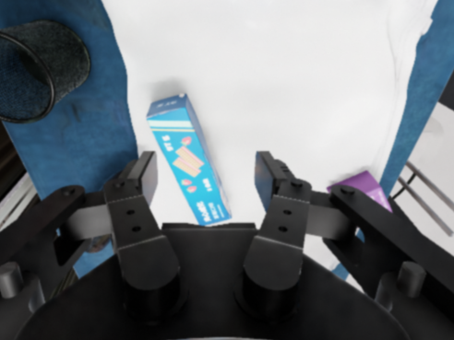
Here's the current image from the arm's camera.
You're trying to reach the black mesh pen holder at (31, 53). Move left or right? Left
Say how far the tool tip is from the blue box at (200, 184). 228 mm
What is the projected distance from the fingertips to the black mesh pen holder along the approach direction? 101 mm
how far till the fingertips are even with pixel (78, 31) 195 mm
State the distance between the gripper fingertips and pixel (143, 80). 223 mm
how far should the hand go to the side and up or down to be in front of pixel (78, 31) 146 mm to the left, 84 mm up
For the fingers to point straight at pixel (356, 89), how much horizontal and vertical travel is needed? 192 mm to the right, 17 mm up
